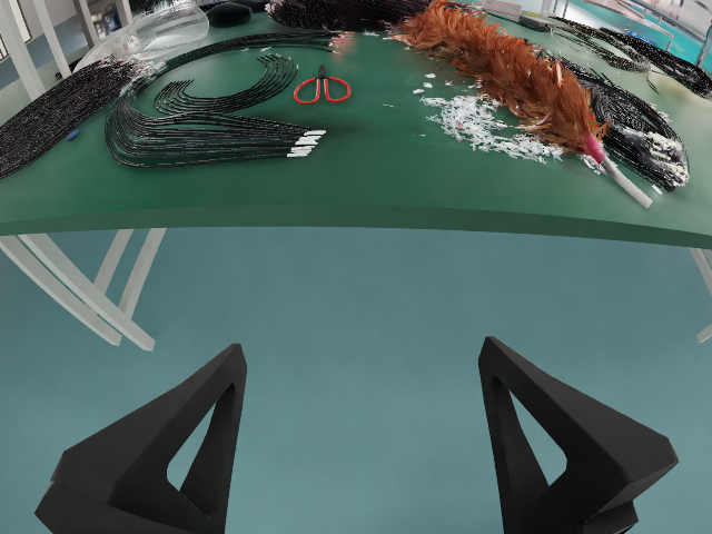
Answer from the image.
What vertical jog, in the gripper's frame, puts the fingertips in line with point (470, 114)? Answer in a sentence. The up/down move of the end effector in its own frame that lines it up with point (470, 114) is 5.4 cm up.
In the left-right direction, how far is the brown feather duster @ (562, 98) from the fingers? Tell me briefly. About 24.7 cm right, I think.
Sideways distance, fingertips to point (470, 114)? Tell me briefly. Probably 13.8 cm right.
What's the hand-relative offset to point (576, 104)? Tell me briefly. Estimate: 26.8 cm right, 9.1 cm up and 29.4 cm forward.
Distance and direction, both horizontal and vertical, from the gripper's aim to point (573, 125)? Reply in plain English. 26.6 cm right and 6.3 cm up to line up with point (573, 125).
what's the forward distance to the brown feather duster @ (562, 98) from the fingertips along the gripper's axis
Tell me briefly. Estimated 29.7 cm.
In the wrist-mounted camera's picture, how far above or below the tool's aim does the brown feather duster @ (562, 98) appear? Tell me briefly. Around 9.3 cm up, I think.
